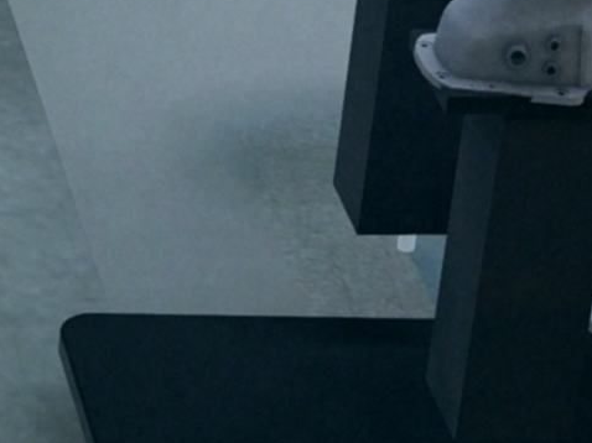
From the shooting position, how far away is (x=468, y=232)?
14.339 feet

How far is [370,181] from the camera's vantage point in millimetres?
4823

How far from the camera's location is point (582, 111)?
13.898 feet

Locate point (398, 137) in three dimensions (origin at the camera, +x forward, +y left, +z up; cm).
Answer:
(480.1, -12.8, 10.5)

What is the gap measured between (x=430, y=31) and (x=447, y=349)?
0.384 m

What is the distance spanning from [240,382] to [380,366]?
0.641 ft

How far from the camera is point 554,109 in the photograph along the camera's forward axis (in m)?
4.227

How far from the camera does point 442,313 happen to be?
4.476 metres

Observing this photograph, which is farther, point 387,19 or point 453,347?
point 387,19

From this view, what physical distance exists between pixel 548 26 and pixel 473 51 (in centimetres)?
8.6

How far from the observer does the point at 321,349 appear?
4.957 meters

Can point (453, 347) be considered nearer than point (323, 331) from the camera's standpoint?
Yes

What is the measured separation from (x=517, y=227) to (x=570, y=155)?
4.07 inches

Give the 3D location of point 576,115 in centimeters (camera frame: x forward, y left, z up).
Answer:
(425.5, -31.2, 11.8)

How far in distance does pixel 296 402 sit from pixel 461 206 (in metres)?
0.530

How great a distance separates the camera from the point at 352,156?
487.8cm

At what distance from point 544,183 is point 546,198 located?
0.78 inches

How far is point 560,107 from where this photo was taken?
422.7 centimetres

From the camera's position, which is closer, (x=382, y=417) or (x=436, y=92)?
(x=436, y=92)

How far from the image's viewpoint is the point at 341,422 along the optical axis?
4.798 metres

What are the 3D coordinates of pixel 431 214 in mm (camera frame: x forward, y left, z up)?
(4866, -172, 9)
